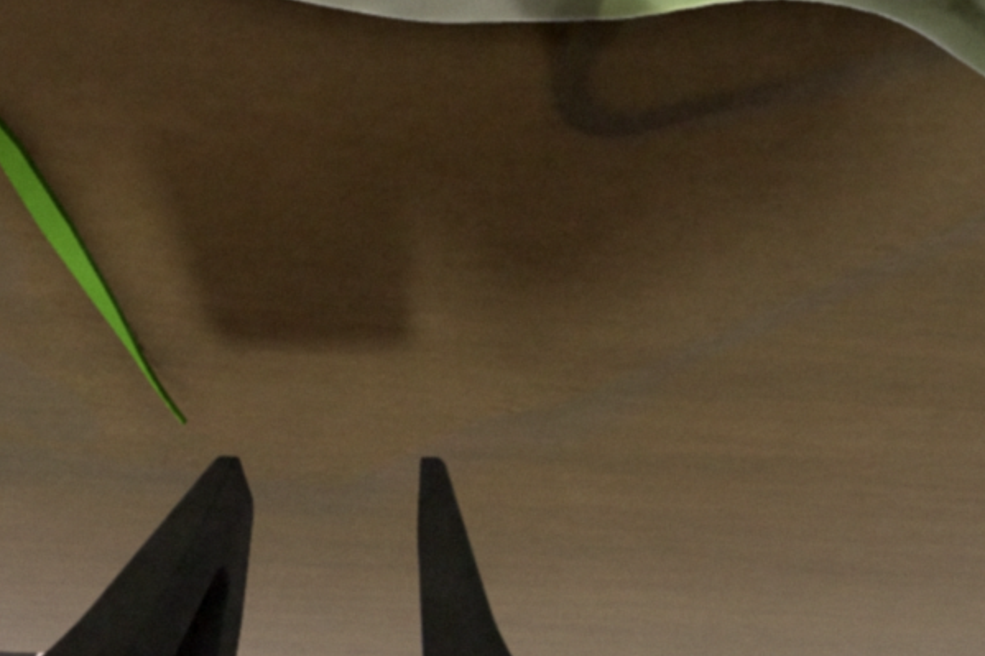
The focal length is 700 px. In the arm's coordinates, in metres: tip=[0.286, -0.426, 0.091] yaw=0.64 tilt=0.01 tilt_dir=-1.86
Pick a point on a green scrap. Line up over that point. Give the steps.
Green scrap: pixel (0, 132)
Where the gripper would land: (365, 252)
Gap right in the picture ≈ -0.064 m
Gap up in the picture ≈ 0.029 m
Picture right, in the arm's axes = (cos(yaw), sin(yaw)) = (cos(0.64), sin(0.64)) = (0.802, 0.597)
Picture up, in the arm's axes = (-sin(yaw), cos(yaw)) = (-0.597, 0.802)
Move = gap right · picture right + gap up · picture up = -0.064 · (0.802, 0.597) + 0.029 · (-0.597, 0.802) = (-0.069, -0.015) m
New position = tip + move = (0.286, -0.426) + (-0.069, -0.015) = (0.217, -0.441) m
Distance to move = √((-0.069)² + (-0.015)²) = 0.071 m
Lined up to begin with (within 0.02 m)? 0.071 ≥ 0.02, so no
